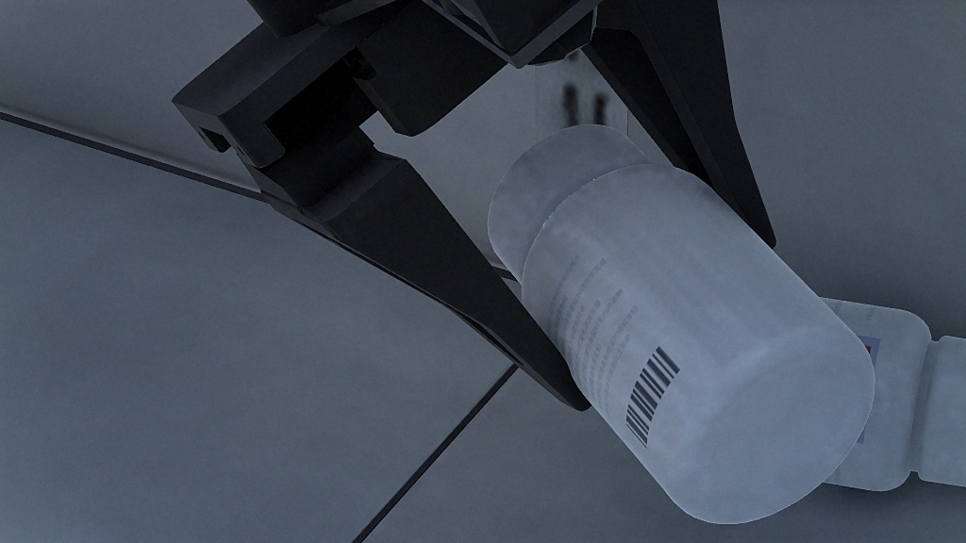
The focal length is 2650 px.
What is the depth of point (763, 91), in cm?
72.8
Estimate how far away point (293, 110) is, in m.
0.563
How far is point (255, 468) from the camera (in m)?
0.737
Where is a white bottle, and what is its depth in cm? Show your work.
Pixel: (663, 294)
Opposite edges: (556, 206), (825, 479)
Size in the image = √((825 - 556)² + (479 - 206)²) = 383 px
Actual size ≈ 7.9 cm
Depth = focal length × actual size / size in the image = 2650 × 7.9 / 383 = 54.7 cm
